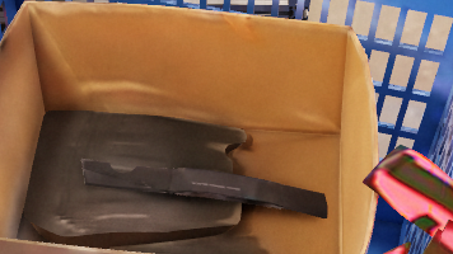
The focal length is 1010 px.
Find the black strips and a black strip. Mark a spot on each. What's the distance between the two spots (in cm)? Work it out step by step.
Black strips: pixel (163, 215), depth ≈ 119.3 cm
Black strip: pixel (248, 187), depth ≈ 120.6 cm
Offset in the image plane ≈ 10.7 cm
Depth offset = 120.6 - 119.3 = 1.3 cm
Distance = sqrt(offset in the image plane^2 + depth offset^2) = sqrt(10.7^2 + 1.3^2) = 10.8 cm
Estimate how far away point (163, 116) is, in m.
1.287
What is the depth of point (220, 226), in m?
1.180
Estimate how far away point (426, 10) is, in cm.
116.2
